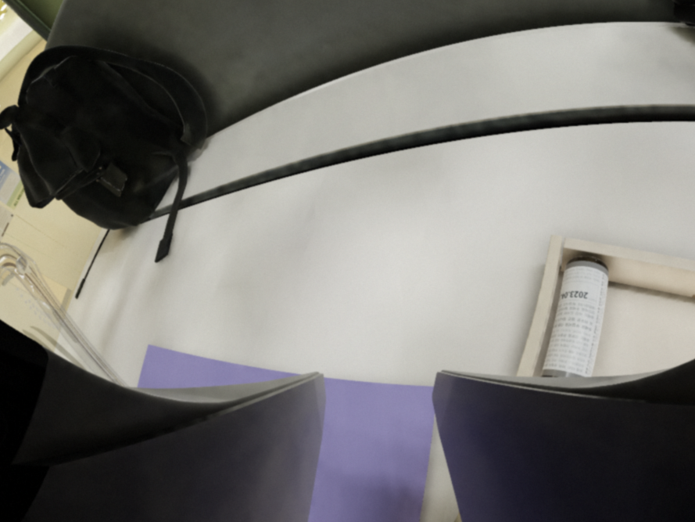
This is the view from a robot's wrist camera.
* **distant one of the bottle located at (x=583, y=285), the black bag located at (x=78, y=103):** The black bag
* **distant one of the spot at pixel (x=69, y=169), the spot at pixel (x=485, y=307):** The spot at pixel (x=69, y=169)
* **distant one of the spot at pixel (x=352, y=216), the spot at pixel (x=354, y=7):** The spot at pixel (x=354, y=7)
